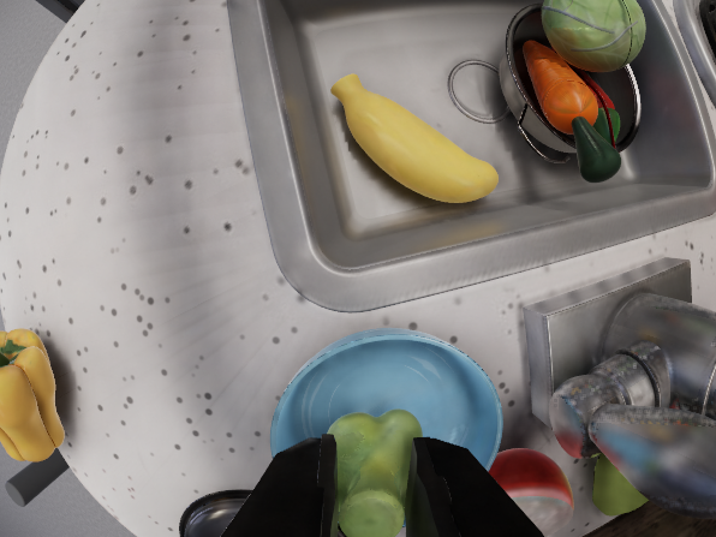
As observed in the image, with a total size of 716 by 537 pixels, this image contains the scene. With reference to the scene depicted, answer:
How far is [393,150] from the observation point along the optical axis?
0.512 ft

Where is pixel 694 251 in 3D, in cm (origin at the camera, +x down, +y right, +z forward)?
(-1.1, 18.4, 13.0)

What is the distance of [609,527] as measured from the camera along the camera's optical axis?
0.443 feet

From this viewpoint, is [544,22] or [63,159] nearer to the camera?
[63,159]

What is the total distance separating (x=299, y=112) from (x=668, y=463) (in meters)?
0.167

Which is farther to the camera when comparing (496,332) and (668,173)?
(668,173)

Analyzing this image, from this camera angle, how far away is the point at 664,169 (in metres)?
0.162

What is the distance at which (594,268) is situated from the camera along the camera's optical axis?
0.418 ft

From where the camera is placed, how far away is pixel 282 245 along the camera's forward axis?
0.121 meters

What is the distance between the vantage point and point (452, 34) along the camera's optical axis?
0.182 metres

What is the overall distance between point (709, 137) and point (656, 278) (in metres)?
0.117

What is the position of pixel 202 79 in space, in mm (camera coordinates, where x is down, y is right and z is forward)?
(-76, -61, 117)

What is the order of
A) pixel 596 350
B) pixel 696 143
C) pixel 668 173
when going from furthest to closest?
pixel 668 173 > pixel 696 143 > pixel 596 350

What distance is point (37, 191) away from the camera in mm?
116

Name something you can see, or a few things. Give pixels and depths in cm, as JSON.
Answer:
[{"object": "green cabbage", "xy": [600, 21], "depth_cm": 11.3}, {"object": "faucet handle", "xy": [626, 425], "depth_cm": 6.1}, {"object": "yellow banana", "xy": [427, 162], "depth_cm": 15.5}, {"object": "yellow bell pepper", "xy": [17, 391], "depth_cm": 8.4}, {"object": "orange carrot", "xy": [573, 114], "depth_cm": 13.2}]

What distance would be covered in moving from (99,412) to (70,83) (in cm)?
16.0

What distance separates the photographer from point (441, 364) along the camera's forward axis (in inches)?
4.80
